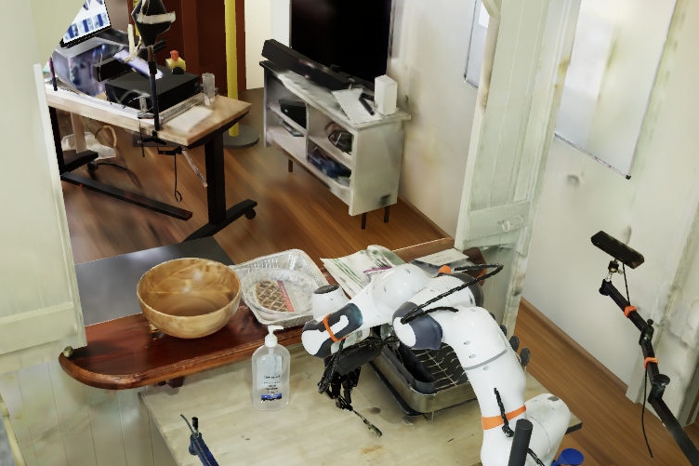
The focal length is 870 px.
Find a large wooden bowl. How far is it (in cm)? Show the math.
Position in the image: (200, 312)
Endpoints: (137, 298), (240, 298)
Apparent size = 240 - 137 = 103 px
Physical size ≈ 26.6 cm
Distance from the camera = focal length · physical size / apparent size = 870 · 26.6 / 103 = 224.7 cm
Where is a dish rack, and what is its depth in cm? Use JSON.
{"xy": [453, 396], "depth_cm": 237.3}
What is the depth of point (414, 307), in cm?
179.8
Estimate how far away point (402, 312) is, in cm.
180.1
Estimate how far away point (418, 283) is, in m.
1.878
